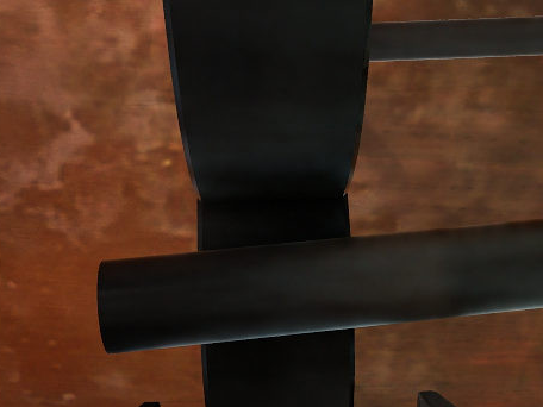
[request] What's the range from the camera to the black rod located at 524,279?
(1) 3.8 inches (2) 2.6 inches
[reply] (2)
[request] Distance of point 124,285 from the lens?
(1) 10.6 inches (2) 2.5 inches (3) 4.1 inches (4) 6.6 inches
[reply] (2)
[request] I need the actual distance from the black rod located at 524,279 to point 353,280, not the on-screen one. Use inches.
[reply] 0.7 inches
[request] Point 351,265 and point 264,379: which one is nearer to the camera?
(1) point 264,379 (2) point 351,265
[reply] (2)
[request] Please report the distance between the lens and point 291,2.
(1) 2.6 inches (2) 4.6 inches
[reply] (1)
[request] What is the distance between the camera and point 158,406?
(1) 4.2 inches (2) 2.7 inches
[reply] (1)
